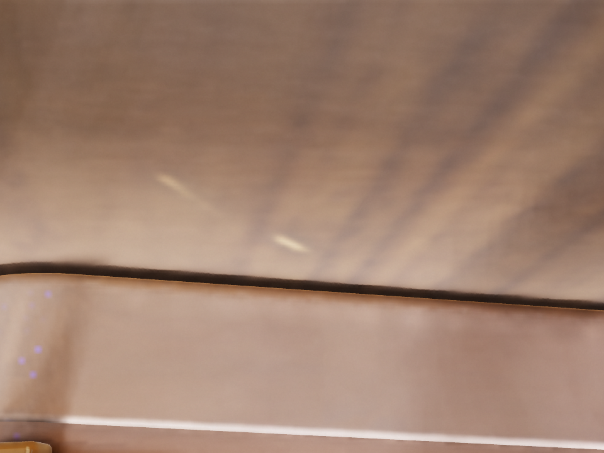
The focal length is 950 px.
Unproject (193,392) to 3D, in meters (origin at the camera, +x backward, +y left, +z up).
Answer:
(-0.105, 0.012, -0.018)

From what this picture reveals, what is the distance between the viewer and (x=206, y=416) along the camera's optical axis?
0.341ft

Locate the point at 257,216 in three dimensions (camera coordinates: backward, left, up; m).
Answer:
(-0.092, 0.004, 0.001)

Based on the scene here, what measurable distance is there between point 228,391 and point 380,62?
53 mm

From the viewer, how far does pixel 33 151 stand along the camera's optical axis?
80mm

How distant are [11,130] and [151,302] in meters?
0.036

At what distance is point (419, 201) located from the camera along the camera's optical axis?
0.086 metres

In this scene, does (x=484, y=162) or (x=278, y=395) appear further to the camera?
(x=278, y=395)

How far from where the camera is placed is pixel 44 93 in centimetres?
7.0

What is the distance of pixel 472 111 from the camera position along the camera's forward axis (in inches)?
2.73

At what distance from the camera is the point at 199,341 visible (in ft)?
0.350

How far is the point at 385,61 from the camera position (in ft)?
0.207

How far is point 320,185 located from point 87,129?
2.1 centimetres

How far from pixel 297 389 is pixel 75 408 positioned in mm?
24

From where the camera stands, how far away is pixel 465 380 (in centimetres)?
10.9

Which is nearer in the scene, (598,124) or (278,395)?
(598,124)

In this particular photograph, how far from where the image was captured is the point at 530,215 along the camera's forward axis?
89 millimetres

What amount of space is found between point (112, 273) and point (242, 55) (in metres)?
0.054

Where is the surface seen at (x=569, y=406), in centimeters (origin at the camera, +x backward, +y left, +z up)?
(-11.0, -3.1, -2.1)
